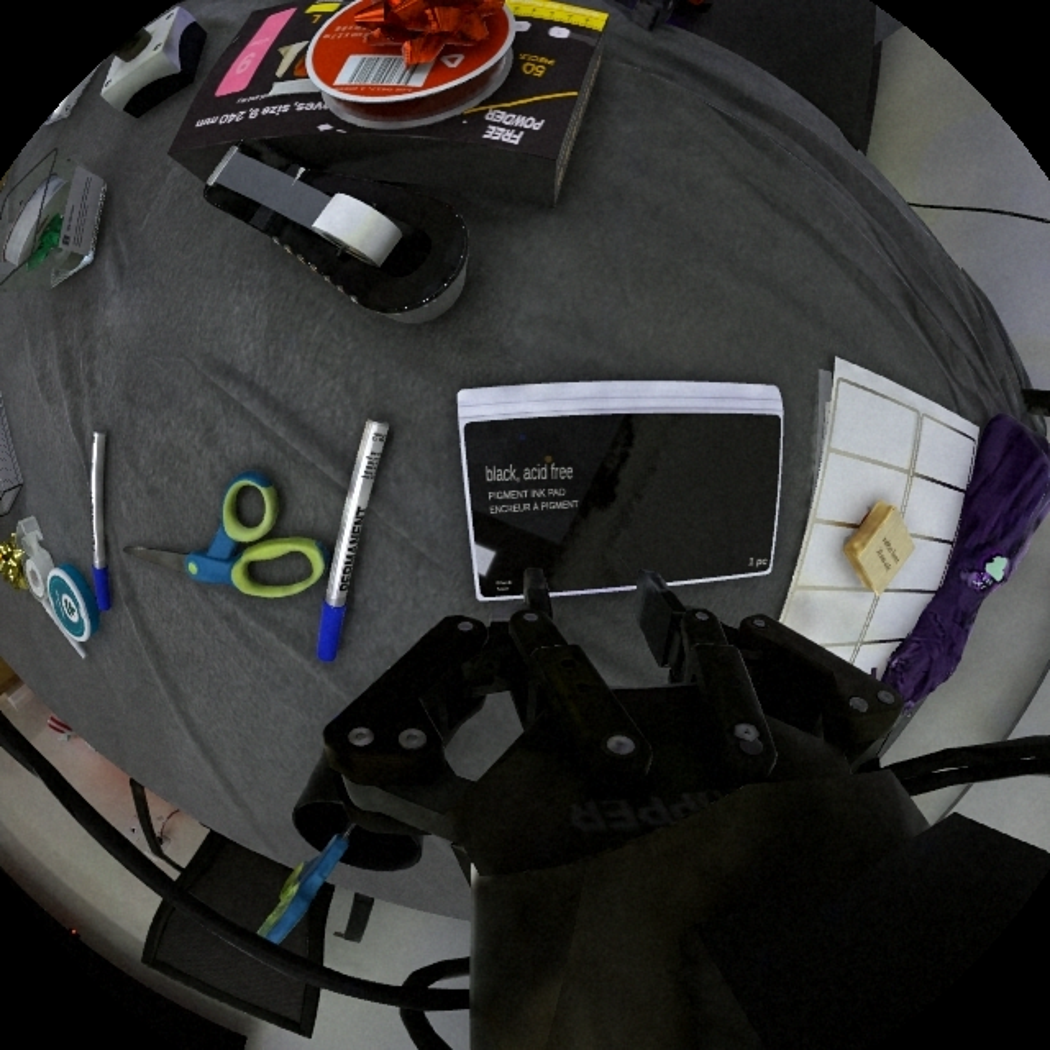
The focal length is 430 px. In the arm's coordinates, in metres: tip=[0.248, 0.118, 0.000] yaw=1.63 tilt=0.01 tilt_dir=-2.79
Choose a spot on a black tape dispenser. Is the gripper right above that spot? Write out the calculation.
Black tape dispenser: at (310, 217)
Spot straight below the gripper: (568, 535)
Error right in the image: about -0.137 m
Error up in the image: about 0.169 m
Image right, in the arm's axes = (cos(yaw), sin(yaw)) = (cos(1.63), sin(1.63)) = (-0.059, 0.998)
Image up, in the arm's axes = (-sin(yaw), cos(yaw)) = (-0.998, -0.059)
Move = error right * image right + error up * image up = -0.137 * (-0.059, 0.998) + 0.169 * (-0.998, -0.059) = (-0.161, -0.147) m
Goal = tip + move = (0.248, 0.118) + (-0.161, -0.147) = (0.087, -0.029) m
Distance to move = sqrt((-0.161)^2 + (-0.147)^2) = 0.218 m
Lined up (within 0.02 m)? 0.218 >= 0.02, so no
